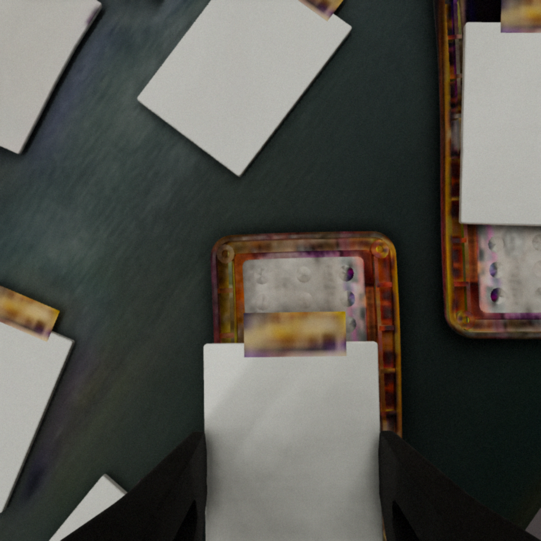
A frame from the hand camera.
Prompt: How far off is point (136, 114) from whoever took this picture?
Response: 0.152 metres

Prompt: Is point (178, 360) less than 0.1 metres from the camera? Return a boolean.
Response: False

Prompt: Determine whether point (207, 401) is located at a distance greater than 0.07 metres from the camera. Return a boolean.
Response: True

